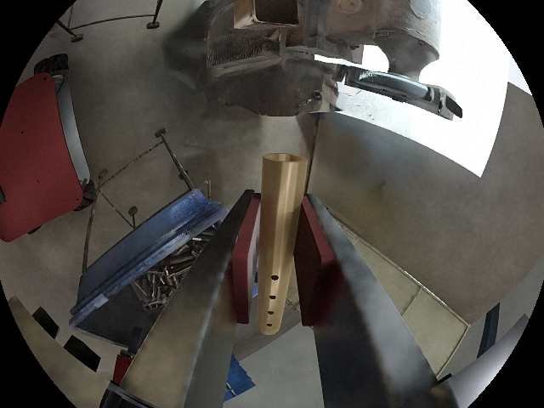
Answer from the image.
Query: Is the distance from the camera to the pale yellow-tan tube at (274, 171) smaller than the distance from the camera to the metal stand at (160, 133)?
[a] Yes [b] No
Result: [a]
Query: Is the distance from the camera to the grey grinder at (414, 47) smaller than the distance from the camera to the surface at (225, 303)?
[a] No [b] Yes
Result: [a]
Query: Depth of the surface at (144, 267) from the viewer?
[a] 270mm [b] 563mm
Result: [a]
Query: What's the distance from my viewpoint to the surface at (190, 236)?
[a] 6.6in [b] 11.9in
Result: [b]
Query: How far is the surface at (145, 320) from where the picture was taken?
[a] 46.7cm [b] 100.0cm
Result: [a]
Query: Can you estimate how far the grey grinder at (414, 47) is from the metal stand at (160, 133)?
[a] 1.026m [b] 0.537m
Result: [a]
